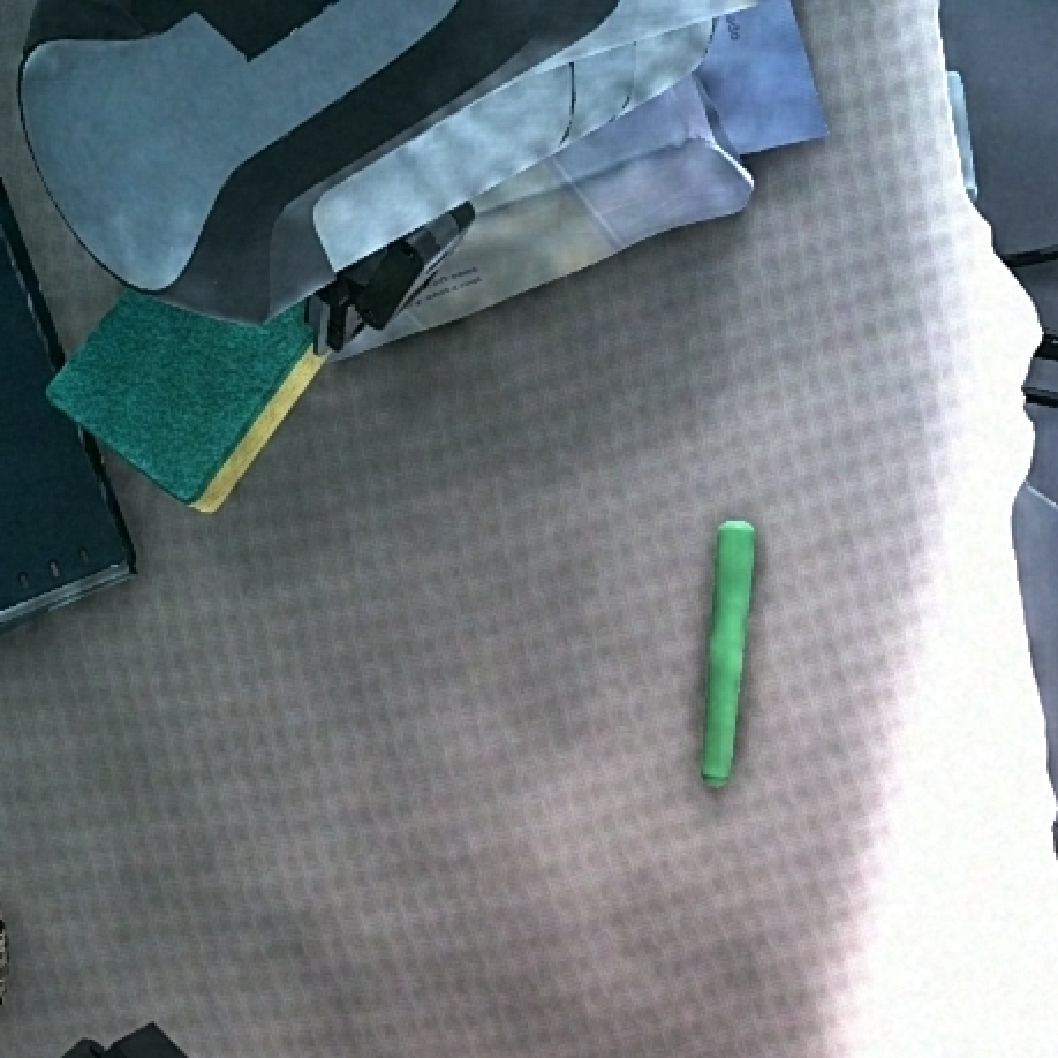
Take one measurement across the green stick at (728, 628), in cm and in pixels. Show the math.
Physical span ≈ 9.4 cm
Edge pixels: (715, 785), (737, 521)
Apparent span = √((737 - 715)² + (785 - 521)²) = 265 px
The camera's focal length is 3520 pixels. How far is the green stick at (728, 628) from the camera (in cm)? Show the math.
Distance from the camera = focal length · physical span / apparent span = 3520 · 9.4 / 265 = 124.9 cm
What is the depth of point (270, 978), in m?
1.27
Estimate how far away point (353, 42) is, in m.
0.73
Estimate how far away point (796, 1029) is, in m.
1.23
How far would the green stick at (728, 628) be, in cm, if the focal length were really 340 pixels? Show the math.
Distance from the camera = focal length · physical span / apparent span = 340 · 9.4 / 265 = 12.1 cm
